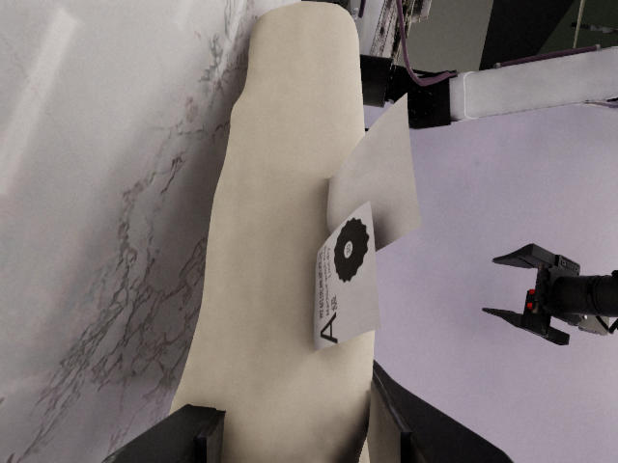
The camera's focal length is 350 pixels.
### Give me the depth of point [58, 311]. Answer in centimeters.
14.1 cm

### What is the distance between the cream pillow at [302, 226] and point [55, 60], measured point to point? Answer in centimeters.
10.2 cm

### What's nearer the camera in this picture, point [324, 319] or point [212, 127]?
point [324, 319]

